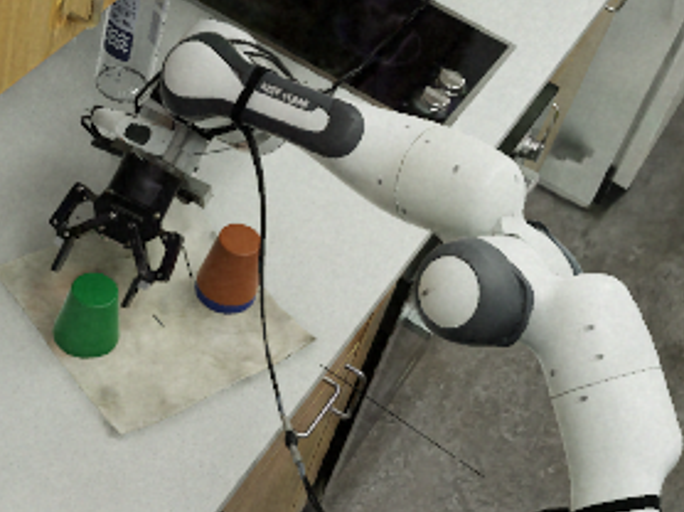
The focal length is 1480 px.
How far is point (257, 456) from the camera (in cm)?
171.1
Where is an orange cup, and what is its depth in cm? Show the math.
Position in the image: (234, 286)
Edge pixels: (226, 304), (230, 224)
Span in pixels = √((230 − 226)² + (304 − 224)²) = 80 px
Actual span ≈ 10.1 cm
Distance from the camera = focal length × actual span / span in pixels = 1480 × 10.1 / 80 = 186.8 cm
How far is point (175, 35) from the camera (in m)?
2.19
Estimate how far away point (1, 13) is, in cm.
121.3
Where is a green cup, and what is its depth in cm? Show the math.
Position in the image: (92, 321)
Edge pixels: (86, 273), (86, 358)
Span in pixels = 358 − 273 = 85 px
Actual span ≈ 10.1 cm
Distance from the camera = focal length × actual span / span in pixels = 1480 × 10.1 / 85 = 175.9 cm
